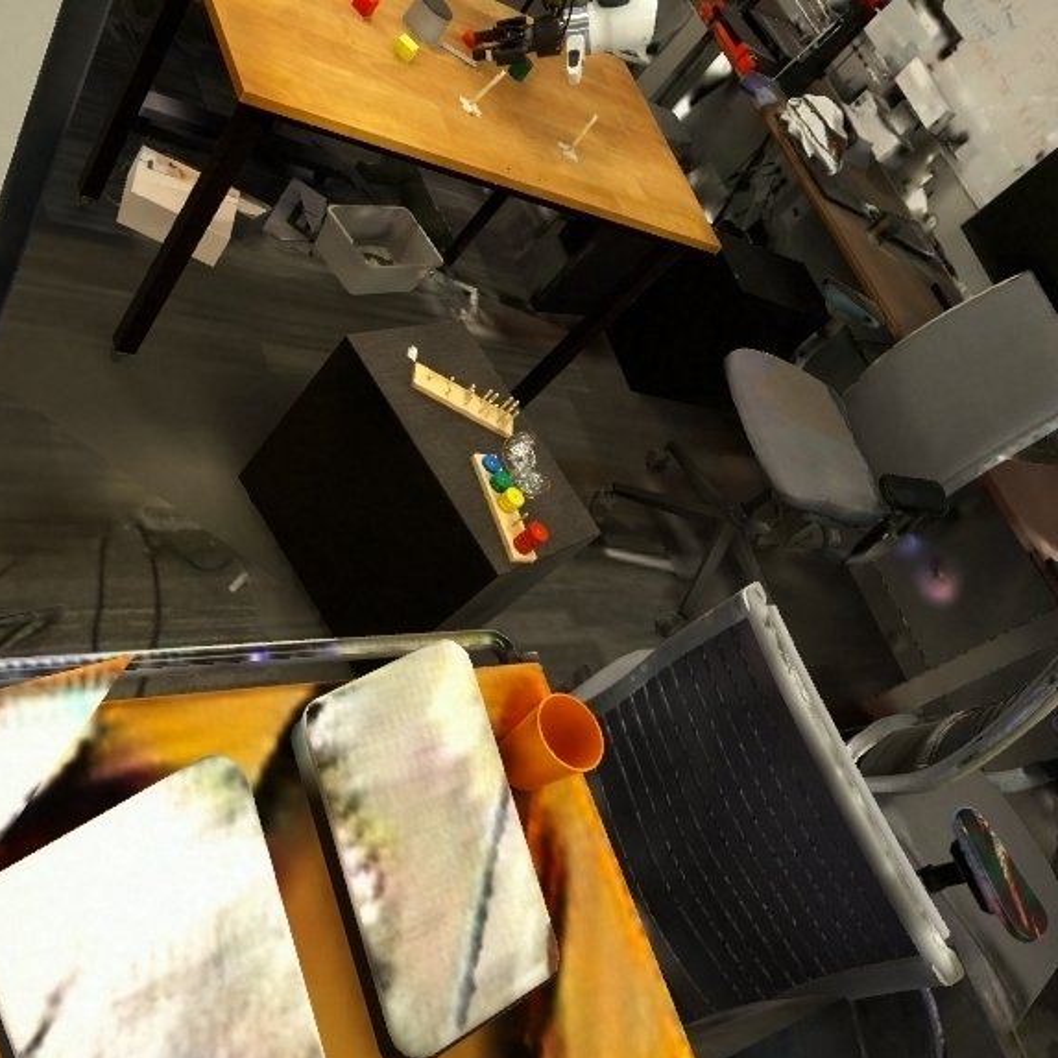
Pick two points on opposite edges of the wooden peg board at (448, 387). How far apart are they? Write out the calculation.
True size ~ 20.5 cm
Opposite edges: (413, 369), (512, 419)
Size in the image = sqrt((512 - 413)**2 + (419 - 369)**2) = 111 px
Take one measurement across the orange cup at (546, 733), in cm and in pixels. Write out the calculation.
True size ~ 7.2 cm
Opposite edges: (537, 705), (561, 779)
Size in the image = sqrt((561 - 537)**2 + (779 - 705)**2) = 78 px
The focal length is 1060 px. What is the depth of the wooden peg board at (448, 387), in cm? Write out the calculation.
Depth = focal length * true size / size in the image = 1060 * 20.5 / 111 = 195.8 cm
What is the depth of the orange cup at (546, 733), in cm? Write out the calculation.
Depth = focal length * true size / size in the image = 1060 * 7.2 / 78 = 97.8 cm
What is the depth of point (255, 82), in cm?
163.6
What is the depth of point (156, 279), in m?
1.95
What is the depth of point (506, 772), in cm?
100.7
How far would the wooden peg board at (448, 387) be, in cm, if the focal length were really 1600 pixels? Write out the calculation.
Depth = focal length * true size / size in the image = 1600 * 20.5 / 111 = 295.5 cm
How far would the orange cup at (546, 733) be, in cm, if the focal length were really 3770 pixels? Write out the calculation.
Depth = focal length * true size / size in the image = 3770 * 7.2 / 78 = 348.0 cm
